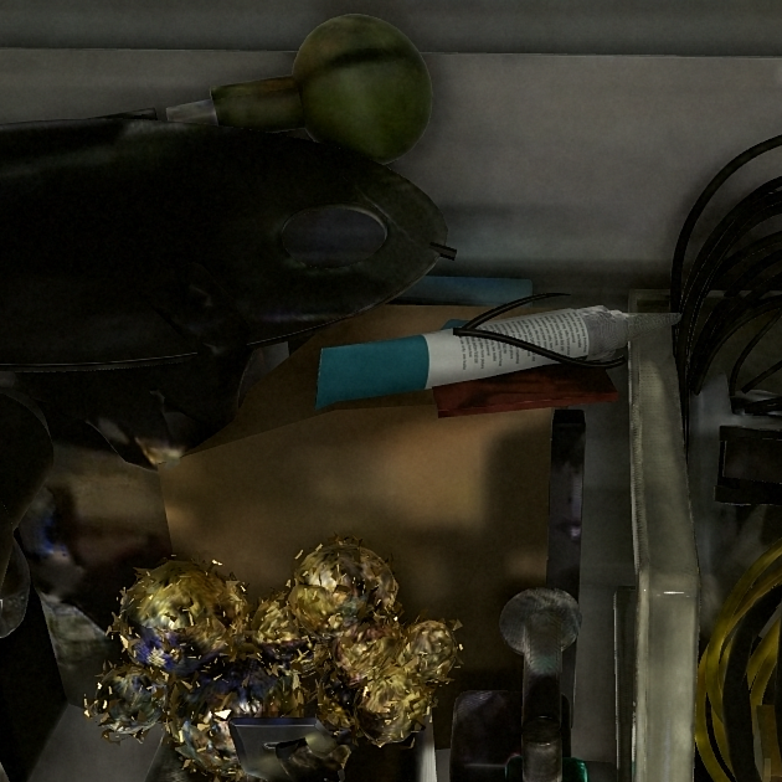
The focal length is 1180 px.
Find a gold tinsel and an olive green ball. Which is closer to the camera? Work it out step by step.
Gold tinsel: pixel (247, 705), depth ≈ 40.2 cm
Olive green ball: pixel (339, 89), depth ≈ 46.4 cm
Compare the depths: 40.2 < 46.4
Closer: gold tinsel
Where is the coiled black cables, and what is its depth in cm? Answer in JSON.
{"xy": [703, 268], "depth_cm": 50.7}
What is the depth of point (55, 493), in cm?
48.7
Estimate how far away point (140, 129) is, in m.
0.46
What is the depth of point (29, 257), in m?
0.43
